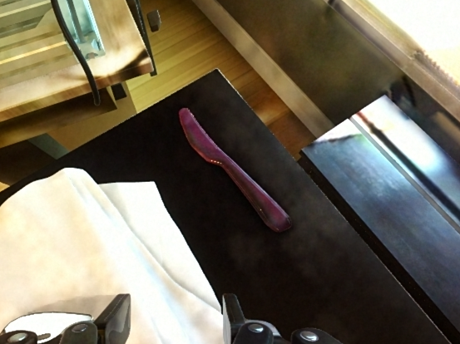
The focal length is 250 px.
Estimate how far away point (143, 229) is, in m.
0.25
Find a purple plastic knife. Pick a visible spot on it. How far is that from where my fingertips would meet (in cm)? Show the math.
Where the fingertips would meet: pixel (176, 309), depth ~ 14.0 cm
Purple plastic knife: pixel (268, 208), depth ~ 25.9 cm
Forward = object depth - fingertip depth = 25.9 - 14.0 = 11.9 cm
Right of the fingertips ~ 8.4 cm
Down from the fingertips ~ -4.0 cm
Distance = sqrt(forward**2 + right**2 + down**2) = sqrt(11.9**2 + 8.4**2 + (-4.0)**2) = 15.1 cm
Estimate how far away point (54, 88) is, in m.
0.33
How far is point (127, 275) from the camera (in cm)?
21.6
